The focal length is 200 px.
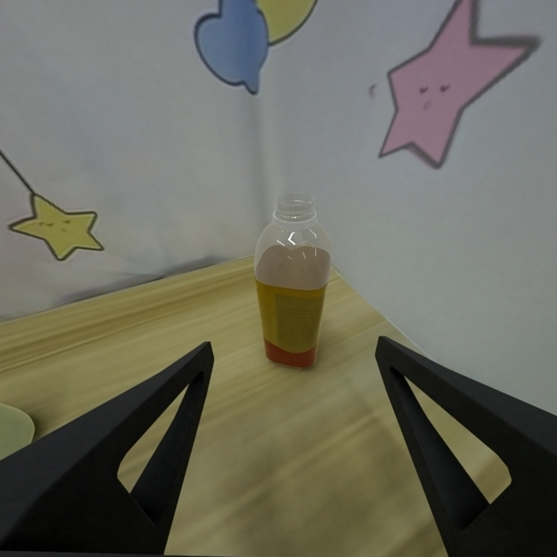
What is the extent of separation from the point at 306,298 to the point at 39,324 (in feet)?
1.245

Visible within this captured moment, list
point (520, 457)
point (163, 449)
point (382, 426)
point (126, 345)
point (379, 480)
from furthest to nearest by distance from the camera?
1. point (126, 345)
2. point (382, 426)
3. point (379, 480)
4. point (163, 449)
5. point (520, 457)

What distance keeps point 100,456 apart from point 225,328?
8.67 inches

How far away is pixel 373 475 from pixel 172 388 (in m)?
0.177

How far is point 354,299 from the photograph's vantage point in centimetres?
29.3

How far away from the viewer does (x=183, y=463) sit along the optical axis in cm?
7.8

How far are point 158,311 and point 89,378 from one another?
0.331ft

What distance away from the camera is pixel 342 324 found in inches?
10.23

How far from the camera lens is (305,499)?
141 mm

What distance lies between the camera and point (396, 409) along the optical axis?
87 millimetres

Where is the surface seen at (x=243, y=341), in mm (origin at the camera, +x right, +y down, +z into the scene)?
(-43, 84, 245)

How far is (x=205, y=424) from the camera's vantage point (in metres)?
0.179

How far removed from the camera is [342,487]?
0.145 metres

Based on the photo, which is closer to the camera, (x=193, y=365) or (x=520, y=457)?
(x=520, y=457)

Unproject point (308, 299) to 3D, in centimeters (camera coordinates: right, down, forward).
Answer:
(2.2, 1.9, 14.4)

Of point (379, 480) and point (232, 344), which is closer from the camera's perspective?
point (379, 480)

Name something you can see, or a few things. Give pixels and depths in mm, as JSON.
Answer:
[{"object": "tea bottle", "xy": [290, 324], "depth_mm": 167}]

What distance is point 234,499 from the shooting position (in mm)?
142
